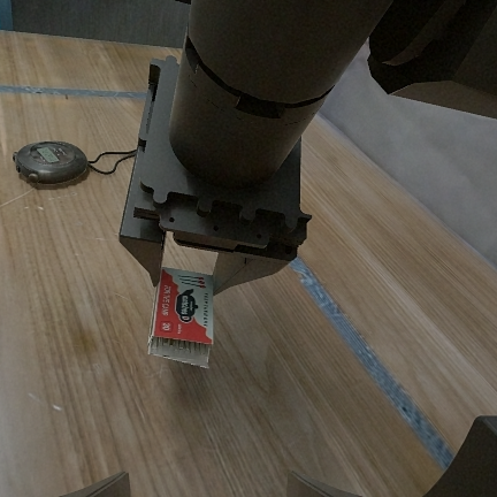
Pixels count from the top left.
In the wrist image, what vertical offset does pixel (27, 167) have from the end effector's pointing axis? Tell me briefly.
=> 73 mm up in the wrist view.
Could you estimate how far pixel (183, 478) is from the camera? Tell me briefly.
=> That's 235 mm.
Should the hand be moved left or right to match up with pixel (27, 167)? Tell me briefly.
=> The answer is left.
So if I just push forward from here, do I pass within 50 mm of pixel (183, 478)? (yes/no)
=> No
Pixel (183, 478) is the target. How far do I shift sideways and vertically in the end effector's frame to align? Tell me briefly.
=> The gripper should go 14 mm left and 79 mm down.
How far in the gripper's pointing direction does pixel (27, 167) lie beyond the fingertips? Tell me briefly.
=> 280 mm more.
